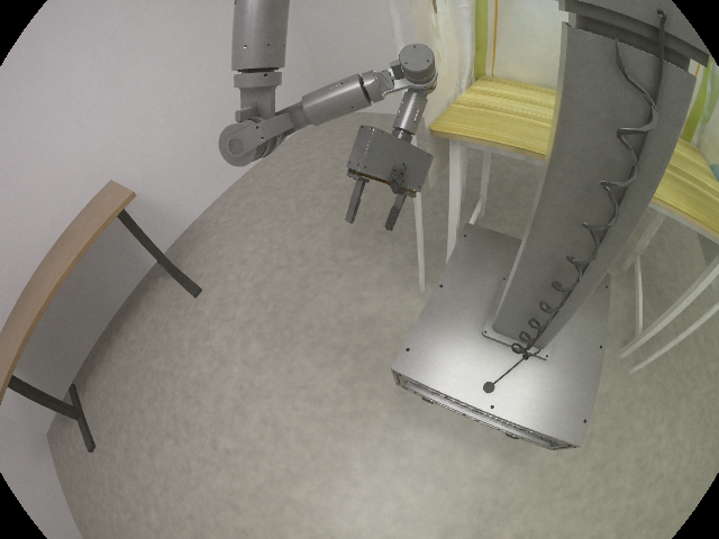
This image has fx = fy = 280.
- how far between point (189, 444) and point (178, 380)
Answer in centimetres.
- 35cm
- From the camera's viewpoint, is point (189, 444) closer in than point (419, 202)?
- Nope
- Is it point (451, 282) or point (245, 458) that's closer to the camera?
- Point (451, 282)
